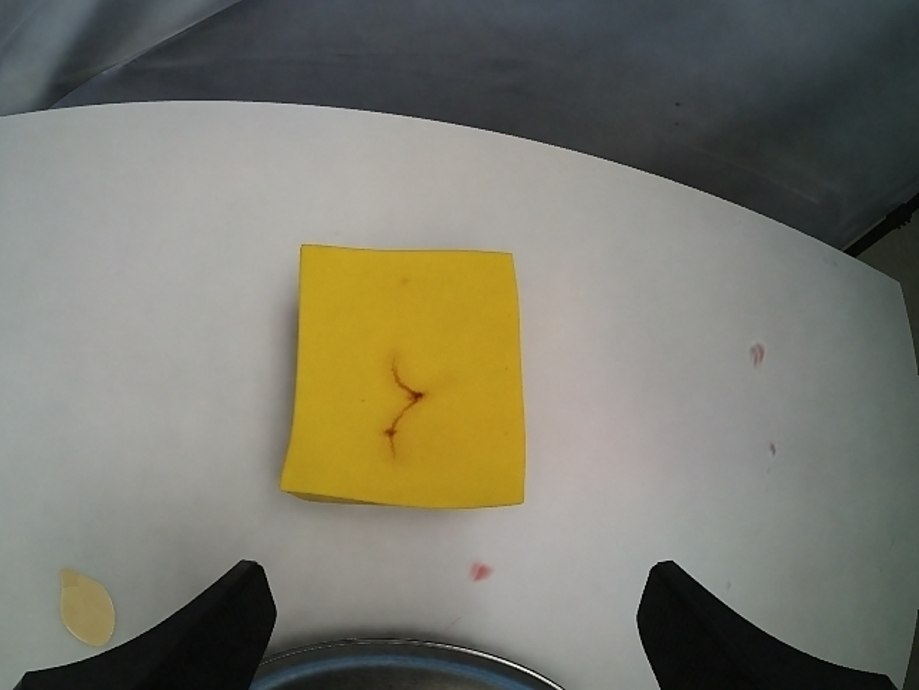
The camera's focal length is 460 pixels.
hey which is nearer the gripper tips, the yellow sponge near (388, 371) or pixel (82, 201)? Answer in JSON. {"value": "yellow sponge near (388, 371)"}
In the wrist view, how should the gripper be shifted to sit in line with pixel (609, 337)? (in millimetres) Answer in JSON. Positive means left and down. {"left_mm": -95, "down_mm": -27}
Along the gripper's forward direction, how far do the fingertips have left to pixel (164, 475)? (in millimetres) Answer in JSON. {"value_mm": 109}
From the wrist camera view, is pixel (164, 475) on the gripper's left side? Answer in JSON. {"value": true}
